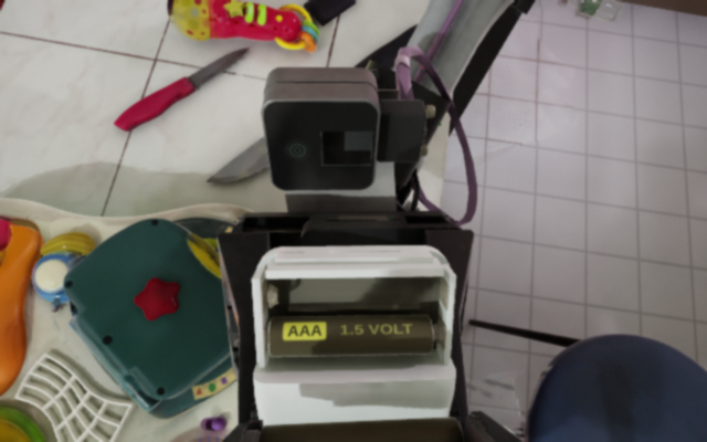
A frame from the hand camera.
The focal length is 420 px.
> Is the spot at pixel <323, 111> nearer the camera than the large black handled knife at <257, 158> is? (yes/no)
Yes
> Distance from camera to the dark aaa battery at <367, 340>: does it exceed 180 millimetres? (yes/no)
No
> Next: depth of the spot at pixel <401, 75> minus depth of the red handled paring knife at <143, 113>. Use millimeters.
-287
